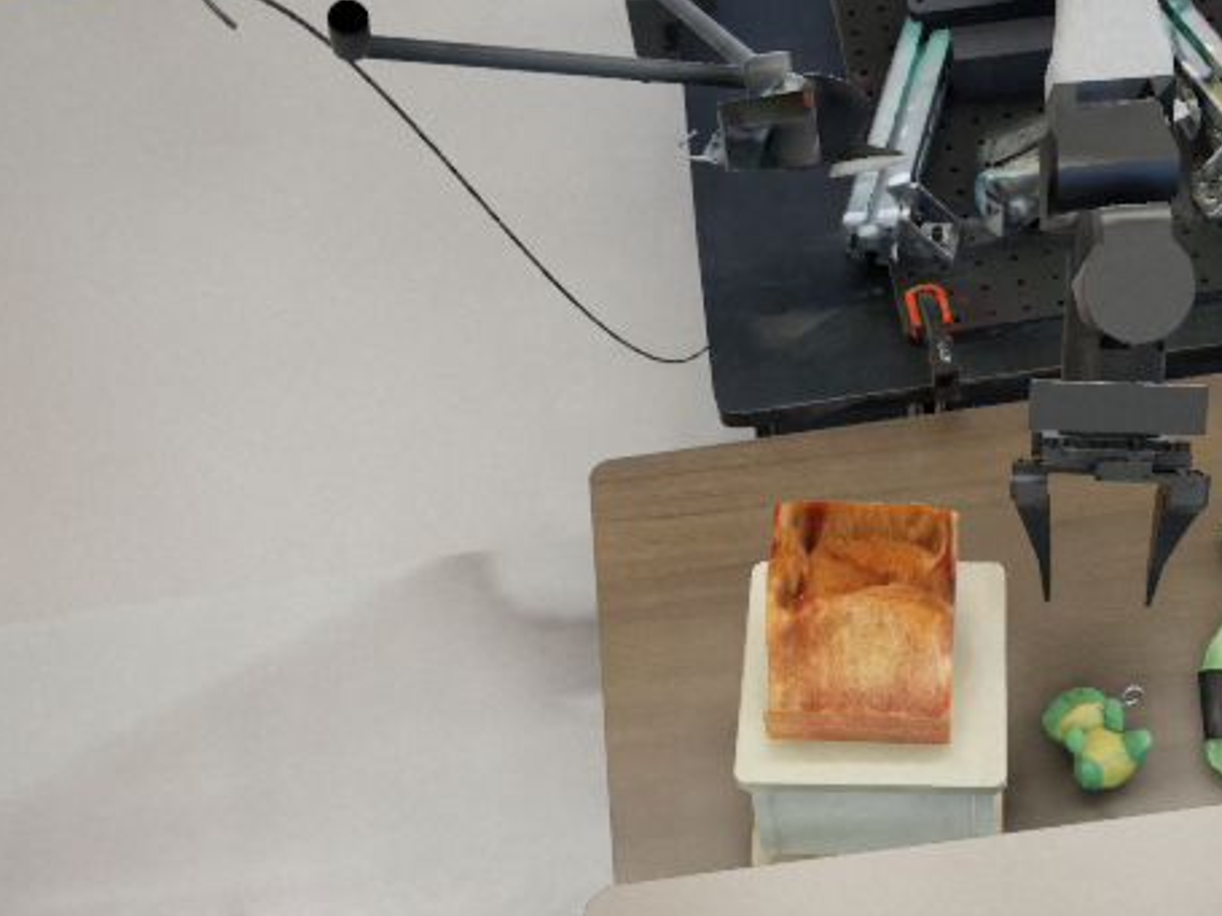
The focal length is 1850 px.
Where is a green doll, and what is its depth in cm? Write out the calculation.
Pixel: (1086, 710)
Edges: (1087, 687), (1108, 787)
Size in the image = √((1108 - 1087)² + (787 - 687)²) = 102 px
True size ≈ 6.1 cm
Distance = focal length · true size / size in the image = 1850 · 6.1 / 102 = 110.6 cm
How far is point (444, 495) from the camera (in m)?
2.228
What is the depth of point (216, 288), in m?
2.476
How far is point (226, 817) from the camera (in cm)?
200.0
